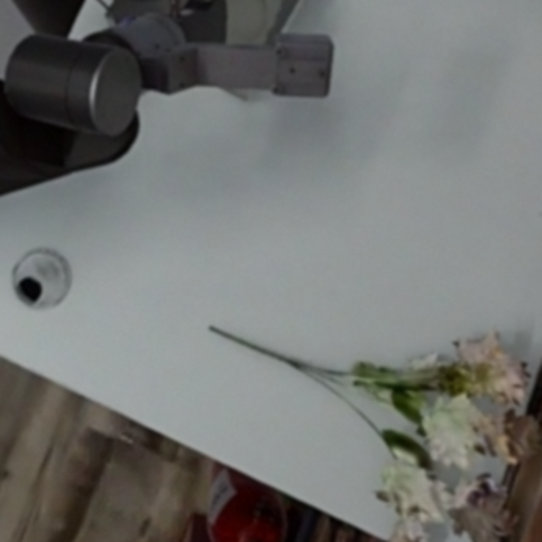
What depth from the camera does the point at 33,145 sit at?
44.3 centimetres

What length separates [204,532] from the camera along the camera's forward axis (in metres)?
1.349

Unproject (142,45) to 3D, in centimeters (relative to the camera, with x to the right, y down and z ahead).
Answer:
(-9.3, -16.3, 45.2)

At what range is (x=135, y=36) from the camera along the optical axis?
45.1 cm

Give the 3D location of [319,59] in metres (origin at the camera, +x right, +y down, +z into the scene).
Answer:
(0.034, -0.153, 0.472)

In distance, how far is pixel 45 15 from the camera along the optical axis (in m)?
0.852

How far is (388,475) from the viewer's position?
0.685 meters

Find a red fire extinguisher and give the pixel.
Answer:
(235,501)

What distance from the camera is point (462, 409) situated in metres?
0.630

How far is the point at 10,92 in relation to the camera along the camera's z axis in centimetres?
41.1

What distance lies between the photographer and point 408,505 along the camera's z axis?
0.664 m

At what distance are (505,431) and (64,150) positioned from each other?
0.460 metres
